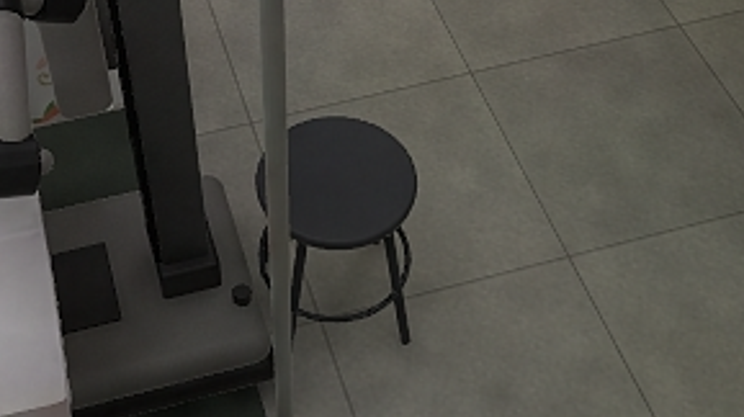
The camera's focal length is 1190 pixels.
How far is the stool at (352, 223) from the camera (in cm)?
246.8
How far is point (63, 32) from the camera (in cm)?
182.7
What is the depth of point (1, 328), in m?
1.824
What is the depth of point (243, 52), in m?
3.204
